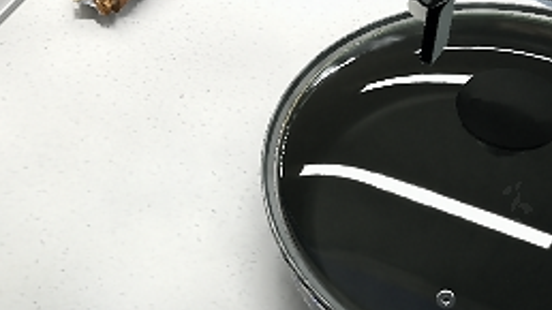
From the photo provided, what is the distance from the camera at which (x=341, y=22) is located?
69.7 cm

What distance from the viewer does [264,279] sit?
55.6cm

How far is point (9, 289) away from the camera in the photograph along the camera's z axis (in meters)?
0.558

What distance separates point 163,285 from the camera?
556 millimetres

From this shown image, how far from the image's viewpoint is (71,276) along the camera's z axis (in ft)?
1.846

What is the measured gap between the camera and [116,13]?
718mm

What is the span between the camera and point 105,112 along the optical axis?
25.60 inches
